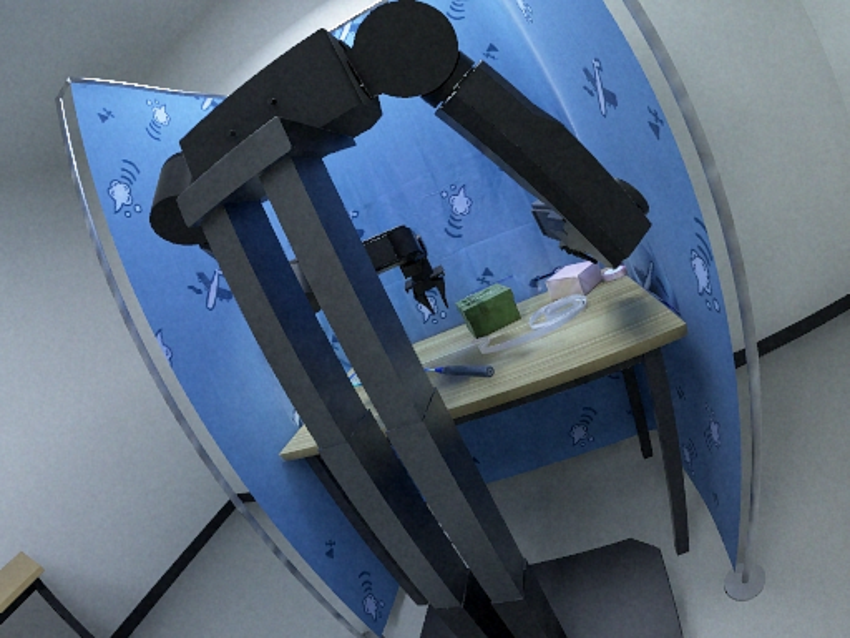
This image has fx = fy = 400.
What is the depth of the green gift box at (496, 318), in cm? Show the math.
Real size ≈ 15.7 cm
Opposite edges: (468, 328), (519, 311)
Size in pixels = sqrt((519 - 468)^2 + (328 - 311)^2) = 54 px
Distance = focal length * real size / size in pixels = 400 * 15.7 / 54 = 116.3 cm
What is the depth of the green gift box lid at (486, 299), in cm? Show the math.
Real size ≈ 16.2 cm
Opposite edges: (460, 312), (511, 288)
Size in pixels = sqrt((511 - 460)^2 + (312 - 288)^2) = 56 px
Distance = focal length * real size / size in pixels = 400 * 16.2 / 56 = 115.7 cm
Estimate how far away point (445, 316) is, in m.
1.378
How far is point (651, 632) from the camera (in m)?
0.526
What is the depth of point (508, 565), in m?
0.454
